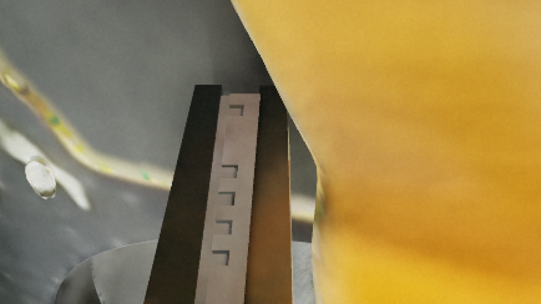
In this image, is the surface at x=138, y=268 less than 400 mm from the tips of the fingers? Yes.
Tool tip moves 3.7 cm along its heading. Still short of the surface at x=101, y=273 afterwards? Yes.
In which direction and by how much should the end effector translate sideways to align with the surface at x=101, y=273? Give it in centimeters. Left: 5.4 cm.
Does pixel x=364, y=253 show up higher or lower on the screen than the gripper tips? Lower.
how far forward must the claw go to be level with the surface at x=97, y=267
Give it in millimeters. 51 mm.
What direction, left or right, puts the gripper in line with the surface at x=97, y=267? Left.
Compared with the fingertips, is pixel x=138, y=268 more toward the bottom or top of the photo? Bottom.
